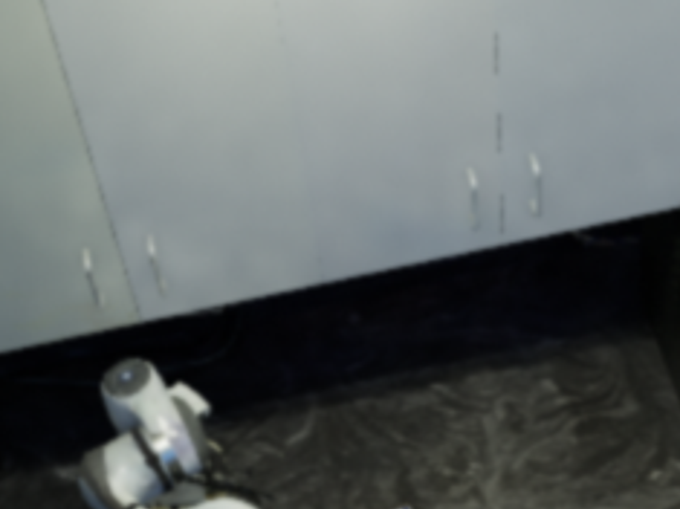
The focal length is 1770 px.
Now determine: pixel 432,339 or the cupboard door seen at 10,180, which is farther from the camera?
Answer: pixel 432,339
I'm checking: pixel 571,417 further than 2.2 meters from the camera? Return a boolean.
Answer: True
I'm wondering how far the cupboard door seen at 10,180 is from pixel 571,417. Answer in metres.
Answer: 1.09
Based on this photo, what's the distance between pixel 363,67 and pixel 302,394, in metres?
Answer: 0.90
